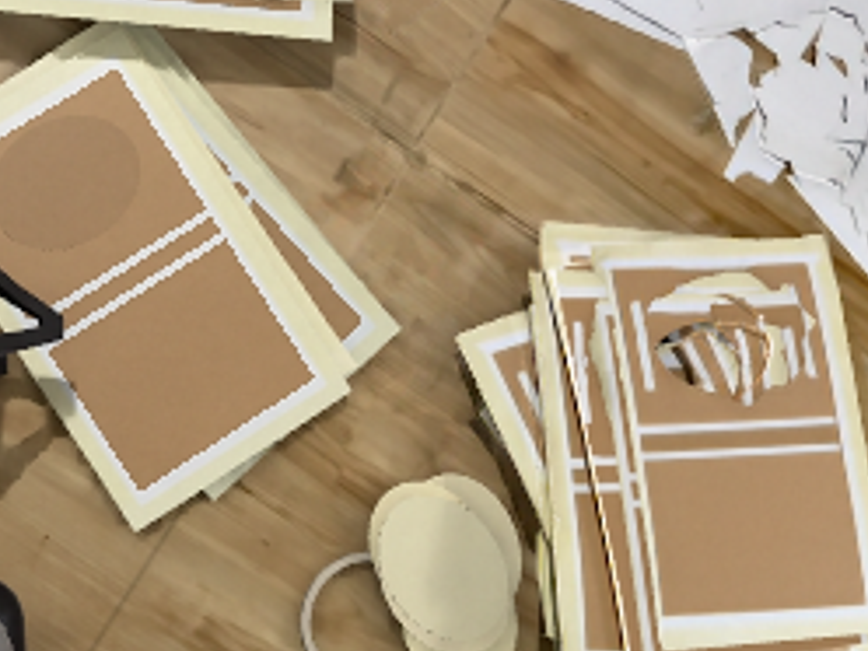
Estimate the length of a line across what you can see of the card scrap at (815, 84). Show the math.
Actual span ≈ 10.8 cm
Opposite edges: (809, 174), (820, 11)
Span in pixels = √((820 − 809)² + (174 − 11)²) = 163 px
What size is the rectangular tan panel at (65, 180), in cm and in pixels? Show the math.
Actual span ≈ 9.5 cm
Opposite edges: (9, 237), (118, 128)
Span in pixels = √((118 − 9)² + (237 − 128)²) = 154 px
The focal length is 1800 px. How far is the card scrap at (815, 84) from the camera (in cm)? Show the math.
Distance = focal length × actual span / span in pixels = 1800 × 10.8 / 163 = 119.3 cm
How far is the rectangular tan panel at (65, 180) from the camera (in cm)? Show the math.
Distance = focal length × actual span / span in pixels = 1800 × 9.5 / 154 = 111.0 cm
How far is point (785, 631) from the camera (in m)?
1.090
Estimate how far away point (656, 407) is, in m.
1.108
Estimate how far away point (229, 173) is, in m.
1.111
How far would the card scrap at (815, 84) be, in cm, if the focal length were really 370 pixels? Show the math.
Distance = focal length × actual span / span in pixels = 370 × 10.8 / 163 = 24.5 cm
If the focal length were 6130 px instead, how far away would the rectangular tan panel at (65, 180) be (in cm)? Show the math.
Distance = focal length × actual span / span in pixels = 6130 × 9.5 / 154 = 378.1 cm
